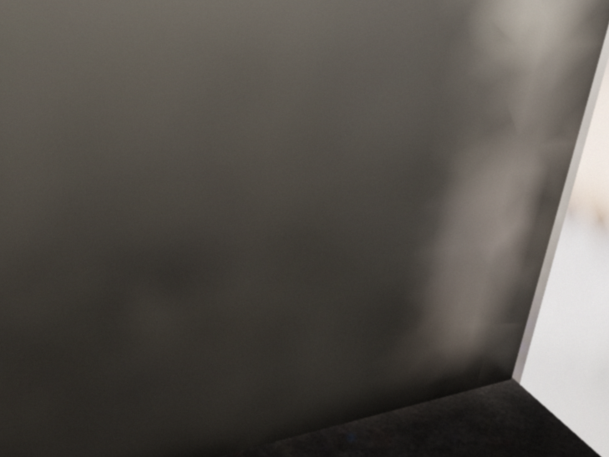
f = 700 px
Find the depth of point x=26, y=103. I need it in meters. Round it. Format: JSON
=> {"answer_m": 1.8}
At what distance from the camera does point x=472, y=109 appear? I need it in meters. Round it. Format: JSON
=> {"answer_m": 2.5}
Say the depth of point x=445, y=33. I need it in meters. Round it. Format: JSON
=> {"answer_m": 2.3}
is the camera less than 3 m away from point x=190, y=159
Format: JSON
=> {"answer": true}
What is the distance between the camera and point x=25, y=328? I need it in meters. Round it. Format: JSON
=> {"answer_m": 2.1}
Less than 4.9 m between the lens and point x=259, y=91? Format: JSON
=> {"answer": true}
